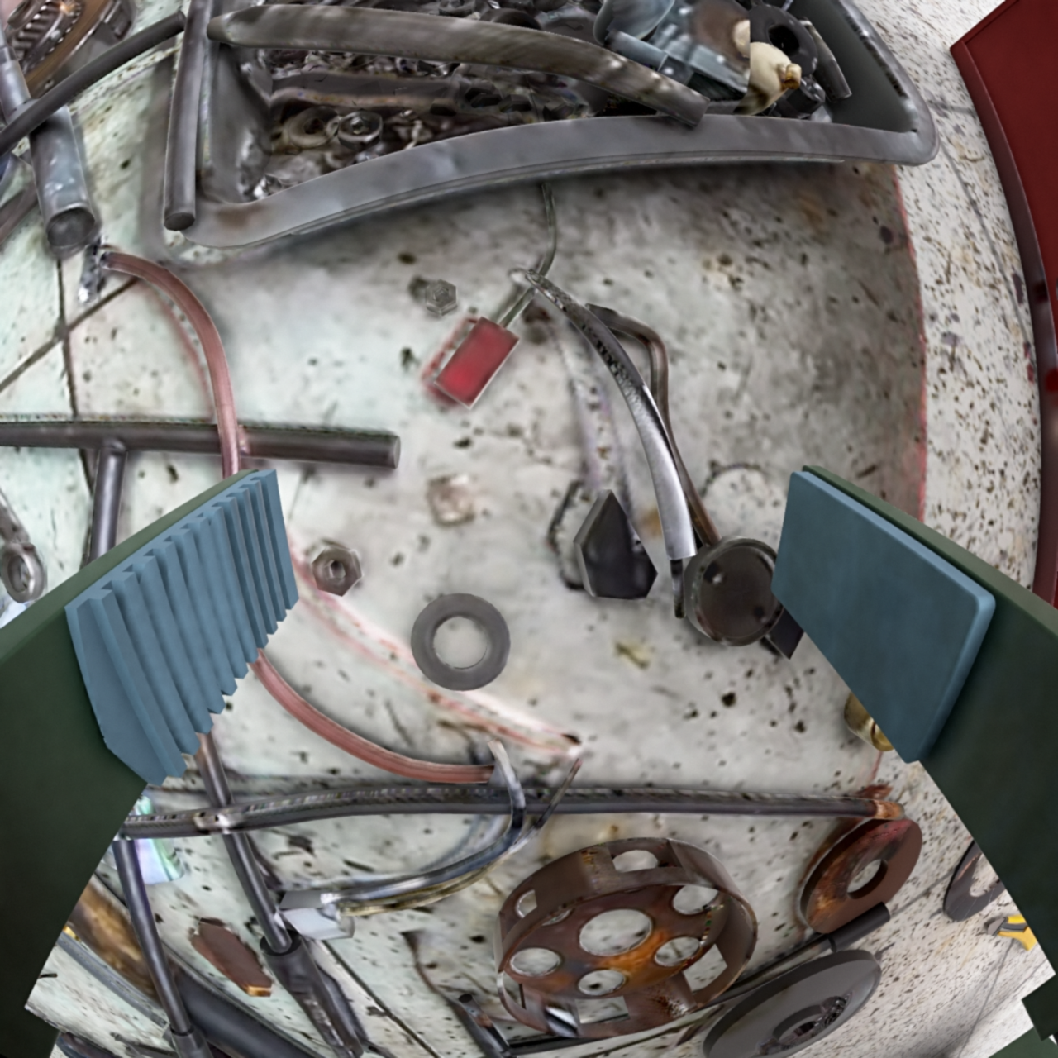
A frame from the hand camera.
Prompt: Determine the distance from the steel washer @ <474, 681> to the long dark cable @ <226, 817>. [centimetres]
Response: 9.3 centimetres

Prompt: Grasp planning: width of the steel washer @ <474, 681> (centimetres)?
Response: 3.0 centimetres

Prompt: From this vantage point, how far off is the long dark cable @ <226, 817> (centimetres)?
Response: 12.8 centimetres

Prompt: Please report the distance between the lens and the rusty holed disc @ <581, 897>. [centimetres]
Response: 13.6 centimetres

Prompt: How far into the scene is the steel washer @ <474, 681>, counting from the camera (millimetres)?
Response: 151 millimetres

